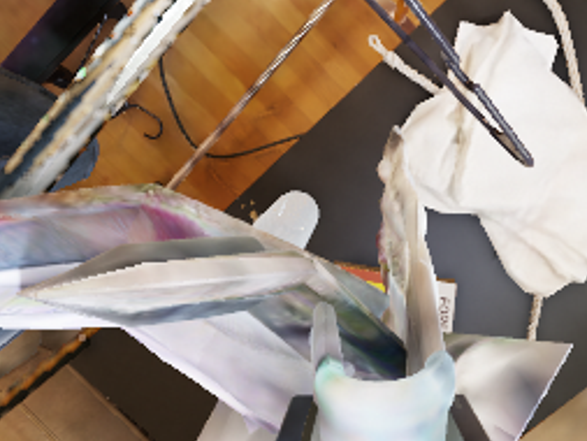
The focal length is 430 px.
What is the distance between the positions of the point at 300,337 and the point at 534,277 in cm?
51.2

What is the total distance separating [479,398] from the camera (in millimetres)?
177

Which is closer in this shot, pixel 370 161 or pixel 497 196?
pixel 497 196

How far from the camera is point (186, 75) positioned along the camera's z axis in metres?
1.05

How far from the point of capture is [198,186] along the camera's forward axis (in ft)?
3.64

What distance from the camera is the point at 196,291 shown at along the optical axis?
112 mm

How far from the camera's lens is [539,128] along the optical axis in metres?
0.47

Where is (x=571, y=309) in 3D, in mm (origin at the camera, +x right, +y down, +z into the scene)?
(402, 130, 569)

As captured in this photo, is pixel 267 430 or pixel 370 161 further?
pixel 370 161

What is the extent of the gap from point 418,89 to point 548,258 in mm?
283

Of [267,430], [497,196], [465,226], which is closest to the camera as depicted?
[267,430]

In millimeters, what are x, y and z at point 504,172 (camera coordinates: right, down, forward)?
(261, -58, 491)

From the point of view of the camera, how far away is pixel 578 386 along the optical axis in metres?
0.60

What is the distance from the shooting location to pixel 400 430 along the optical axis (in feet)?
0.30

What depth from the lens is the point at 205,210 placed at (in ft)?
0.55

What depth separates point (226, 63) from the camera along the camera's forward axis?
1022 millimetres

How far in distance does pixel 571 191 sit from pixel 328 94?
62.9 centimetres

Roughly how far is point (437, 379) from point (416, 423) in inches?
0.40

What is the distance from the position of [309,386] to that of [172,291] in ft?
0.28

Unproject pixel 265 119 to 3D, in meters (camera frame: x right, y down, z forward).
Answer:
(-0.057, -0.240, 1.037)

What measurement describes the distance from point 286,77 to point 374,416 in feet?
3.23

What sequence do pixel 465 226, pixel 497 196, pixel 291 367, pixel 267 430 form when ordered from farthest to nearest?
pixel 465 226, pixel 497 196, pixel 267 430, pixel 291 367
